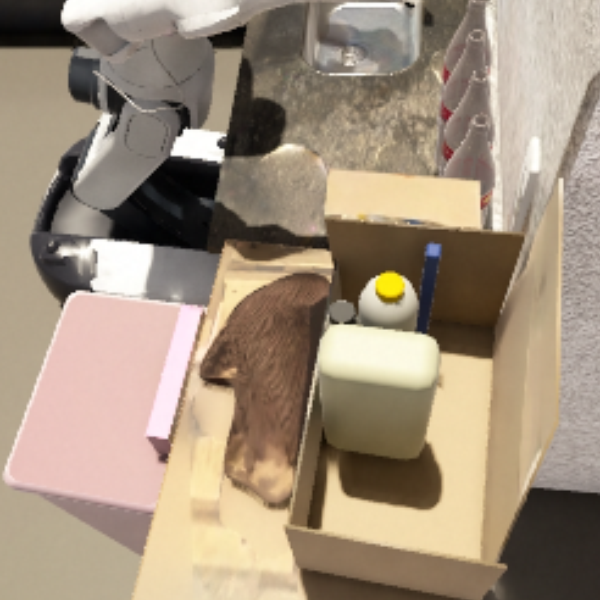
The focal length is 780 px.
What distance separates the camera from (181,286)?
207.0 centimetres

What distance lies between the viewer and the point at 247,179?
156.1 centimetres

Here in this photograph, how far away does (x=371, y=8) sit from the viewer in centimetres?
199.3

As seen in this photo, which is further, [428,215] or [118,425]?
[118,425]

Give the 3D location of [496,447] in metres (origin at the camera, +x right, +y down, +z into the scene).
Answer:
(0.277, 0.209, 1.139)

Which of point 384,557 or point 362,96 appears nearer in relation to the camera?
point 384,557

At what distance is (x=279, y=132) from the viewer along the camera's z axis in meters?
1.614

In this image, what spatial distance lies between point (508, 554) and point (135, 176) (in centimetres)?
134.4

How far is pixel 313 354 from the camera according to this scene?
126.4 cm

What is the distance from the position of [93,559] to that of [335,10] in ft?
5.183

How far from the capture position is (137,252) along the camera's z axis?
210.2 cm

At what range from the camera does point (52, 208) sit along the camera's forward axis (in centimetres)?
231.8

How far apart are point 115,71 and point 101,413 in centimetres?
75.3

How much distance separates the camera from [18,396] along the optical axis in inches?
91.49

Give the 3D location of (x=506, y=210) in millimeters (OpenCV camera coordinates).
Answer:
(352, -155, 1370)

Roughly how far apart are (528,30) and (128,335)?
0.857 m

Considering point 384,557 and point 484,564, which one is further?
point 384,557
